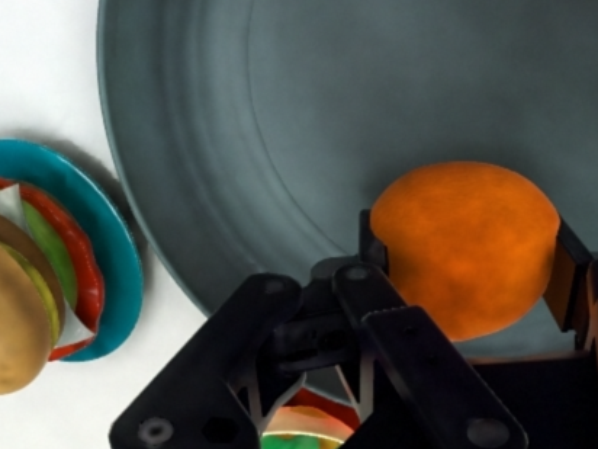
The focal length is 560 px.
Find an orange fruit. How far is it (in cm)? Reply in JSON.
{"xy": [465, 230], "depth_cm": 13.5}
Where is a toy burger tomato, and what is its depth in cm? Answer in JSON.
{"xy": [68, 230], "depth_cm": 18.0}
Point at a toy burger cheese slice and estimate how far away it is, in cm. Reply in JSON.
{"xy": [41, 284], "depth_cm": 15.6}
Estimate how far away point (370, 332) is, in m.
0.096
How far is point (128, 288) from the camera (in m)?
0.198
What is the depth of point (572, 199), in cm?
18.9
